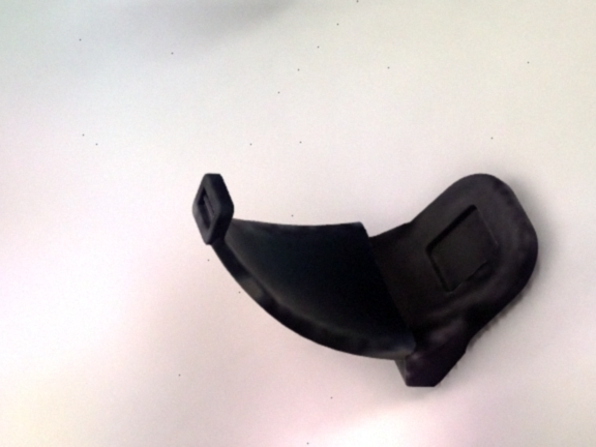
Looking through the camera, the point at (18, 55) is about 793 mm away.
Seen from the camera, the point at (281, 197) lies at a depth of 686 mm.
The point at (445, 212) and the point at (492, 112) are 29 mm apart.
